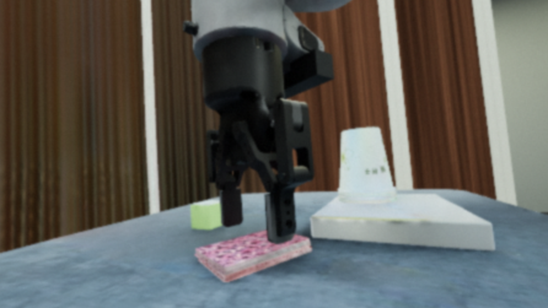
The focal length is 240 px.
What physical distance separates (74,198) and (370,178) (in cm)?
70.5

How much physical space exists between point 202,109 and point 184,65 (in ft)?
0.619

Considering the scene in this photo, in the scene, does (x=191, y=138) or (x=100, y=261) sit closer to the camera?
(x=100, y=261)

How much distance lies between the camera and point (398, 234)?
0.723 ft

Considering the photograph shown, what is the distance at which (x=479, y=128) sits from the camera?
3.655ft

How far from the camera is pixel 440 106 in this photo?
1074mm

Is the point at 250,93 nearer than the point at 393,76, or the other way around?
the point at 250,93

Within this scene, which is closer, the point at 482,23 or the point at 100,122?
the point at 100,122

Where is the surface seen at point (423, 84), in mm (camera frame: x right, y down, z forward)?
(662, -311, 1061)

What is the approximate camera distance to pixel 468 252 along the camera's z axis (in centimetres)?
19.5

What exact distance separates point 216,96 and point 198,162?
79.5 centimetres

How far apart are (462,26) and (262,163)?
1448 mm

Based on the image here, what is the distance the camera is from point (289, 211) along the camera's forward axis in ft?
0.581

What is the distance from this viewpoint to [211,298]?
0.147 metres

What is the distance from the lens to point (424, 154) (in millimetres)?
1036

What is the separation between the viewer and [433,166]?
104.2 cm

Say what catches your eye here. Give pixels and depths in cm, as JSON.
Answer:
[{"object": "white paper cups", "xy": [355, 149], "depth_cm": 32.8}, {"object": "pink speckled slab", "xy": [231, 275], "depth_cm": 16.9}, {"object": "white book", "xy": [425, 219], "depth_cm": 21.9}]

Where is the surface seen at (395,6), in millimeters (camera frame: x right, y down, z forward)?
(536, -654, 1057)
